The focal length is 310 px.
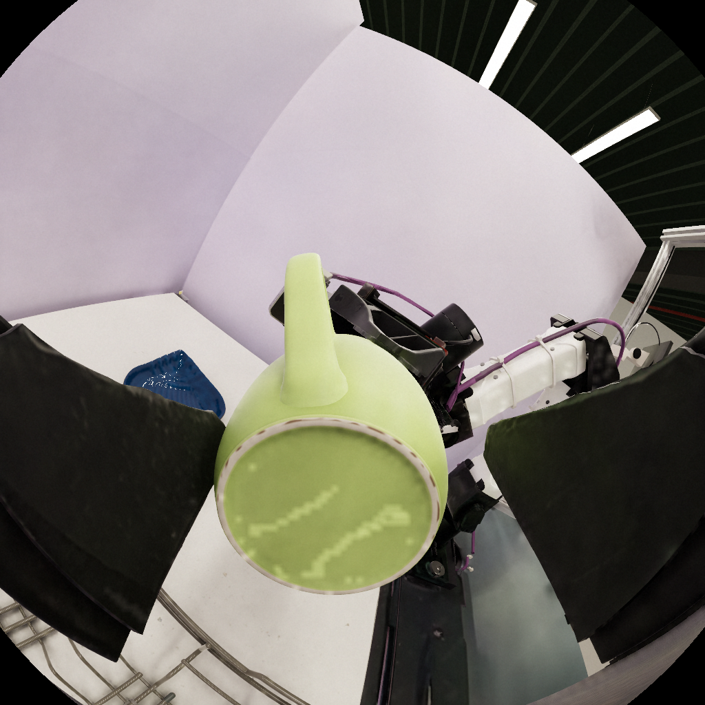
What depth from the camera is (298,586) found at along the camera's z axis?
68 mm

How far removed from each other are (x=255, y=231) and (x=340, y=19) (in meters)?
0.61

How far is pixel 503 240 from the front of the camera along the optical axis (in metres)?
0.61

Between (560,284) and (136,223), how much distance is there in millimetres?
941

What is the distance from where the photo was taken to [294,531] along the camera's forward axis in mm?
67

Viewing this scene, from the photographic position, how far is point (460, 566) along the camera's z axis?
0.45 m

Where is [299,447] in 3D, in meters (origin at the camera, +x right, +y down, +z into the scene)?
(-0.012, 0.021, 0.065)

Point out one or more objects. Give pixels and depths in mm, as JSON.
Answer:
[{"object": "green mug", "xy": [374, 478], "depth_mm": 66}, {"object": "grey wire dish rack", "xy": [202, 636], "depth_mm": 131}]

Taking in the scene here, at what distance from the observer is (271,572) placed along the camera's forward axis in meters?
0.07

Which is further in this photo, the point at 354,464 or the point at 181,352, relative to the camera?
the point at 181,352

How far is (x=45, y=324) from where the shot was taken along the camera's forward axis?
12.99 inches

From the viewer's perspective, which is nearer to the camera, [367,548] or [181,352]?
[367,548]

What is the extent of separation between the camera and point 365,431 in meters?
0.06

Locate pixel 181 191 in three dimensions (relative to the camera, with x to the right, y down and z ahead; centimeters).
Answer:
(-36.3, -34.2, 52.2)

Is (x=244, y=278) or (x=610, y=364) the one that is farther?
(x=244, y=278)

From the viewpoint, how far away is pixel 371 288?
0.26m

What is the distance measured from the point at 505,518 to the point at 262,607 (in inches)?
28.15

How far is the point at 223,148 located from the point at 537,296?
0.79 meters
